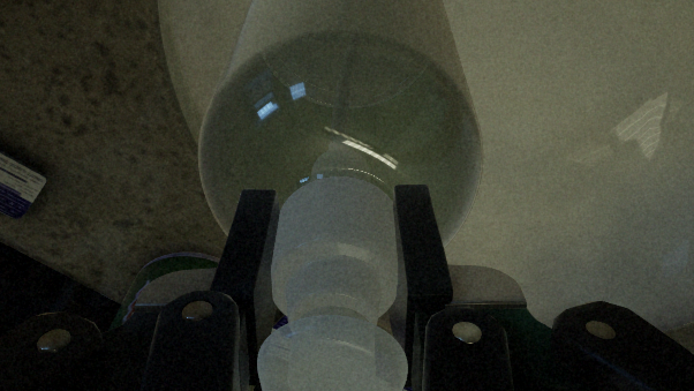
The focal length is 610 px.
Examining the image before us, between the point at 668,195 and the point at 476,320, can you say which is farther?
the point at 668,195

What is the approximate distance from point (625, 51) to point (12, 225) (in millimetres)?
412

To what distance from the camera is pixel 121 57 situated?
0.929ft

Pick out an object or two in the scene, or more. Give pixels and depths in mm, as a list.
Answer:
- purple white packet strip (10, 180): 318 mm

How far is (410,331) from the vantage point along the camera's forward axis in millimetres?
101

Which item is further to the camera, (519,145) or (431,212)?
(519,145)

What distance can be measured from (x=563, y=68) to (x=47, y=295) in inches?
15.12

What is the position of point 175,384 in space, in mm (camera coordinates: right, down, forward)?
(-22, 24, 77)

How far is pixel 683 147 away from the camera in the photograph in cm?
44.6

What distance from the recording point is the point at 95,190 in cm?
33.2

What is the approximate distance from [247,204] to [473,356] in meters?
0.058

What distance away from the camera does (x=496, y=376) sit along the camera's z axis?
80 millimetres

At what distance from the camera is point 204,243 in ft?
1.162

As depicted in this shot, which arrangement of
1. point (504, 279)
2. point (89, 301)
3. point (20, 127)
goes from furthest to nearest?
point (89, 301) → point (20, 127) → point (504, 279)

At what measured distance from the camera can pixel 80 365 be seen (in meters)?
0.082

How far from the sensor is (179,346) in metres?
0.083

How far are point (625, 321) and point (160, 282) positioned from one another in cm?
7.3

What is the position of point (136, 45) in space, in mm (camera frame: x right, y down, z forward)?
(-96, -69, 279)
